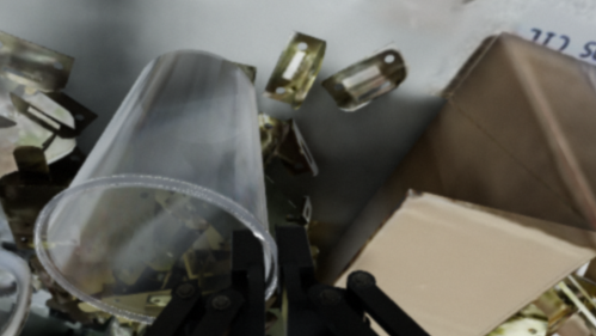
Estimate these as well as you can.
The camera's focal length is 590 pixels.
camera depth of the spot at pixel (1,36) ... 0.260 m
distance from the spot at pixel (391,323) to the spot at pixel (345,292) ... 0.016 m
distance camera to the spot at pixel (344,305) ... 0.143 m
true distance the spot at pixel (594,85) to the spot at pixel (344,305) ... 0.184 m
